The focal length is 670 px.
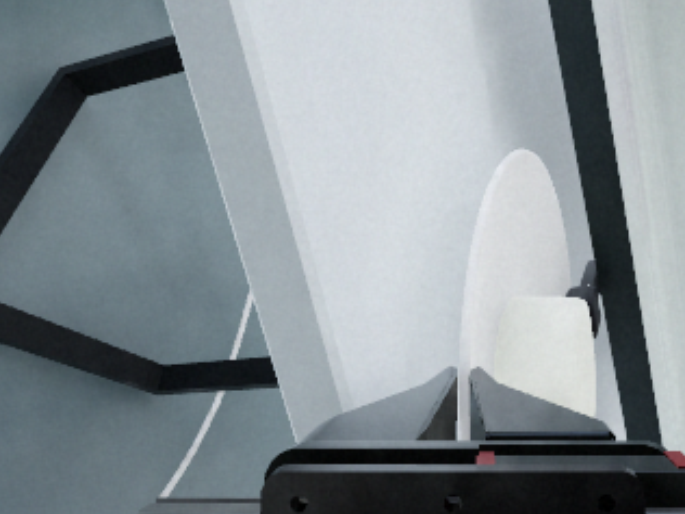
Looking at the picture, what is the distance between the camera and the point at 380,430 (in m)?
0.110

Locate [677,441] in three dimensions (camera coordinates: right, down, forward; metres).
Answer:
(0.172, 0.094, 0.311)

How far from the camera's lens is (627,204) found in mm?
284

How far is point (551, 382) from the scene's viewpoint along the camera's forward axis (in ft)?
0.701

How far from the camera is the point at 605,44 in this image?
0.876 feet

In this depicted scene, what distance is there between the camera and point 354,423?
115mm

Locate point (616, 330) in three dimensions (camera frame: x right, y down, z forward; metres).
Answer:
(0.135, 0.036, 0.304)

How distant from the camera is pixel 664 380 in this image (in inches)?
11.91

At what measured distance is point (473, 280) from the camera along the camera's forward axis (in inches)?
7.06

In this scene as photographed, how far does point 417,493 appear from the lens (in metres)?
0.085

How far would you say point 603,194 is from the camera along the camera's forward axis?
11.27 inches
